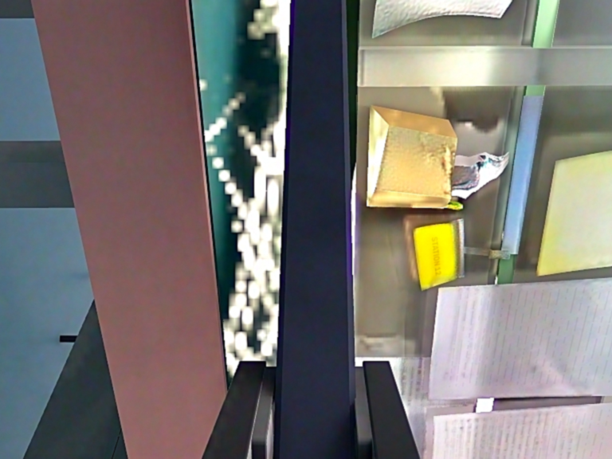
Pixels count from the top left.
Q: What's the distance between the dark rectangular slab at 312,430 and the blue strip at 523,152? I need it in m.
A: Roughly 0.762 metres.
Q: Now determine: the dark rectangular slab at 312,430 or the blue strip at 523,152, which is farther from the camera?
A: The blue strip.
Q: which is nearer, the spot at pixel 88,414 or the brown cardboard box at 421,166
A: The spot at pixel 88,414.
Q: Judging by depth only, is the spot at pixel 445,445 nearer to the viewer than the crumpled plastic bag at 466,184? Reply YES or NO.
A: NO.
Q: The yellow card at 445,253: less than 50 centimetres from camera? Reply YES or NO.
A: NO.
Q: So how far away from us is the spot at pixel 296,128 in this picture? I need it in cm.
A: Roughly 19.7 centimetres.
